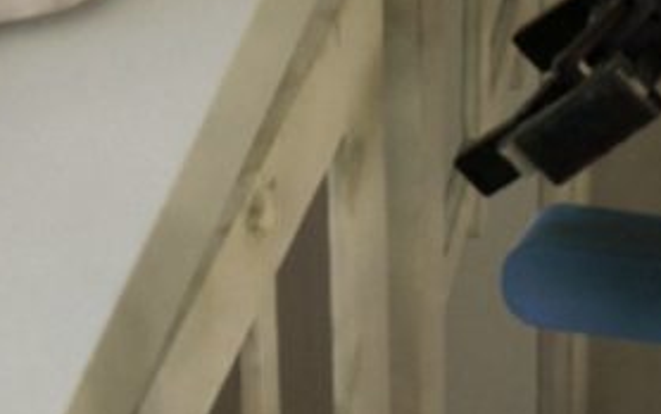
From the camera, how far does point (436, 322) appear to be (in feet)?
7.304

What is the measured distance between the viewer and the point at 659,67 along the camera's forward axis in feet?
6.270

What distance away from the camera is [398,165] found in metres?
2.133

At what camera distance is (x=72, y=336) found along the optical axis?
1604mm

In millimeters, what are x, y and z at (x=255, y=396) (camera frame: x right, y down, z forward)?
(-30, 75, 1917)

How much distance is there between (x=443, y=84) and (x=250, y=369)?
0.300 m

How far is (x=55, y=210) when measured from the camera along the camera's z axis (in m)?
1.662

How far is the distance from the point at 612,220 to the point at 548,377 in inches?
49.47

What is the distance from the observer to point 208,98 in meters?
1.718

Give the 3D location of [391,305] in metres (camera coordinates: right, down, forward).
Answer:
(0.027, 0.045, 2.179)

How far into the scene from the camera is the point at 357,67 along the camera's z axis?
199.9 cm

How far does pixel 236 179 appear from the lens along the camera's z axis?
1.858m

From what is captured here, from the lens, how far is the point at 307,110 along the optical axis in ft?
6.317

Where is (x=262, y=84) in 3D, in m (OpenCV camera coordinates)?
(-0.025, -0.046, 1.798)
